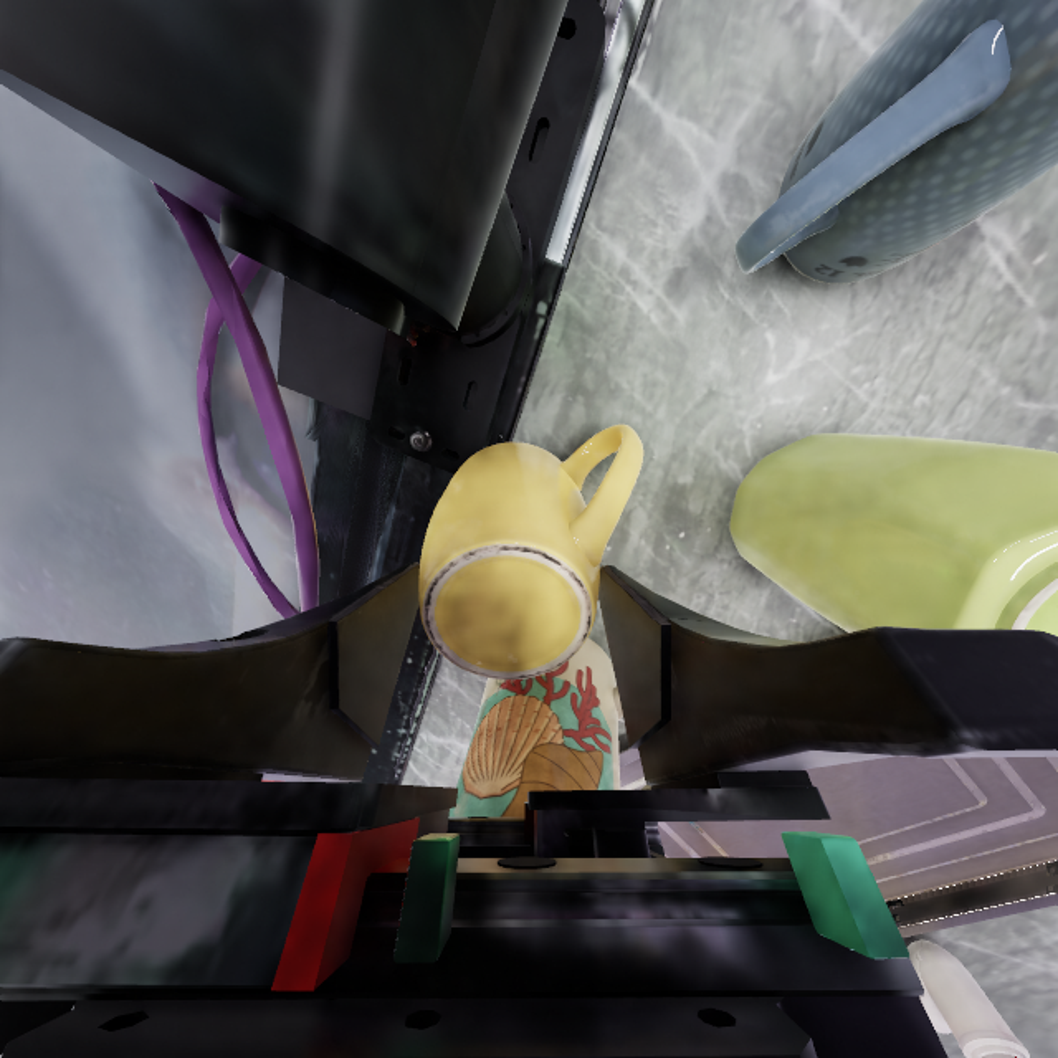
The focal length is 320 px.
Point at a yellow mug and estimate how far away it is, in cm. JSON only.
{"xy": [483, 587], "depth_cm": 10.2}
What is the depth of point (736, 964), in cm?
2.5
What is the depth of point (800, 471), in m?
0.142
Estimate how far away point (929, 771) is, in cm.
21.4
